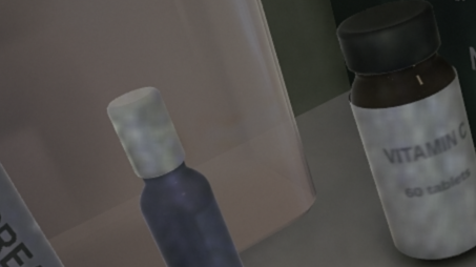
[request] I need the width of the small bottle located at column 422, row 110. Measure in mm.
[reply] That'd be about 45 mm.
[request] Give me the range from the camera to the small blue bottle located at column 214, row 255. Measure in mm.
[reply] It's roughly 265 mm from the lens.
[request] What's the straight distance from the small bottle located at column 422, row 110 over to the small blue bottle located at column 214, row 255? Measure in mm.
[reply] Around 100 mm, point to point.
